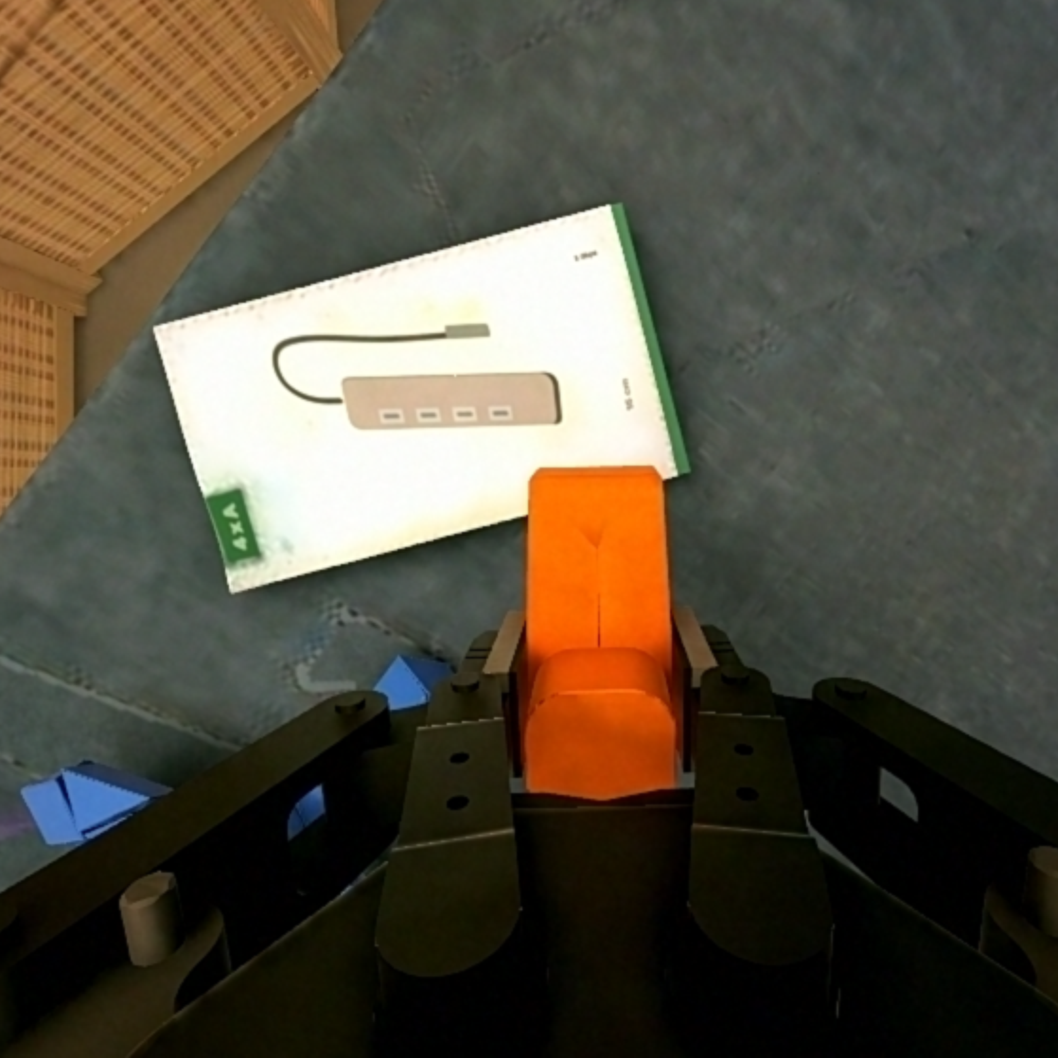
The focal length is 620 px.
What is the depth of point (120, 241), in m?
0.953
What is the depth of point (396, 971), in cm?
4.8
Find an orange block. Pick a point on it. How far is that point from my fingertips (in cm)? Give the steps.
Where the fingertips would meet: pixel (600, 657), depth: about 14.9 cm
Orange block: pixel (614, 517), depth: about 14.0 cm
Ahead = object depth - fingertip depth = 14.0 - 14.9 = -0.9 cm
Right of the fingertips: about 0.3 cm
Down from the fingertips: about -3.3 cm
Total distance = sqrt(ahead^2 + right^2 + down^2) = sqrt((-0.9)^2 + 0.3^2 + (-3.3)^2) = 3.4 cm
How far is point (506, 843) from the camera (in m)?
0.061
